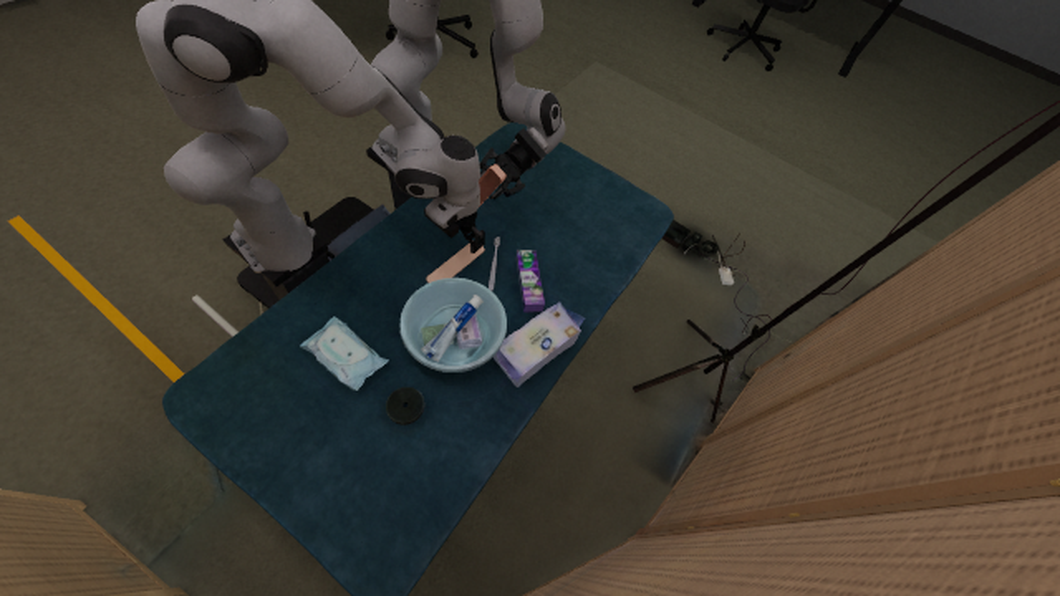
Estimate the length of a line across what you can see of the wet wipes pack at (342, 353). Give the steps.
Physical size: about 9.7 cm
Edges: (329, 370), (357, 337)
Size in the image = sqrt((357 - 329)^2 + (370 - 337)^2) = 43 px
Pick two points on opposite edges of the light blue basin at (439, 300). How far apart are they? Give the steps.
Physical size: about 25.9 cm
Edges: (399, 325), (506, 325)
Size in the image = 506 - 399 = 107 px
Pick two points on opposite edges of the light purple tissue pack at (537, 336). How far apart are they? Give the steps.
Physical size: about 10.8 cm
Edges: (527, 323), (553, 357)
Size in the image = sqrt((553 - 527)^2 + (357 - 323)^2) = 43 px
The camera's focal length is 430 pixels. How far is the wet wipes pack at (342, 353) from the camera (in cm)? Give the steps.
Depth = focal length * physical size / size in the image = 430 * 9.7 / 43 = 97.0 cm
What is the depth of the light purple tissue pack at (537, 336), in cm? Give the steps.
Depth = focal length * physical size / size in the image = 430 * 10.8 / 43 = 108.0 cm
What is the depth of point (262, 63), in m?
0.643
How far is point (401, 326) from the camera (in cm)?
104.7
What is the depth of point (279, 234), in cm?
106.1
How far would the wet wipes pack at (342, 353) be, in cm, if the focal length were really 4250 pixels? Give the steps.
Depth = focal length * physical size / size in the image = 4250 * 9.7 / 43 = 958.7 cm
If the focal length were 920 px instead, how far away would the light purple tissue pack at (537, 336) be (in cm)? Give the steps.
Depth = focal length * physical size / size in the image = 920 * 10.8 / 43 = 231.1 cm
